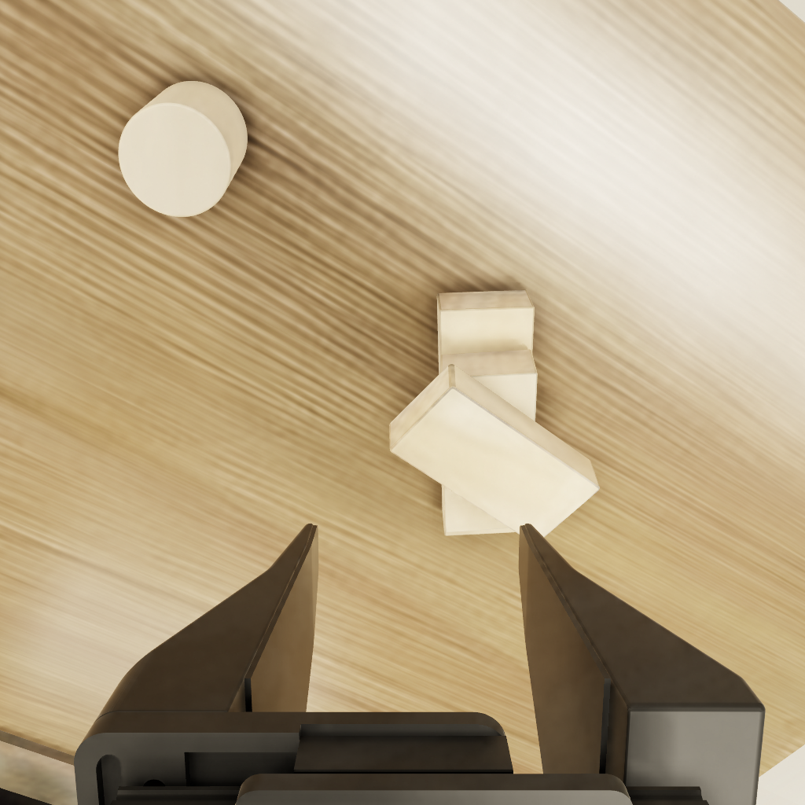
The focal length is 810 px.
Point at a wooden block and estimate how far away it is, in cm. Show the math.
Position in the image: (486, 462)
Endpoints: (412, 400), (572, 513)
Size in the image = √((572 − 412)² + (513 − 400)²) = 196 px
Actual size ≈ 6.3 cm
Distance from the camera = focal length × actual size / size in the image = 810 × 6.3 / 196 = 26.0 cm
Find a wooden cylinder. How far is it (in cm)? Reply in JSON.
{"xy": [170, 136], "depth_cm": 20.6}
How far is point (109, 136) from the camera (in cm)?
23.6
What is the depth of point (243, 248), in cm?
25.5
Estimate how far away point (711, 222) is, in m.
0.253
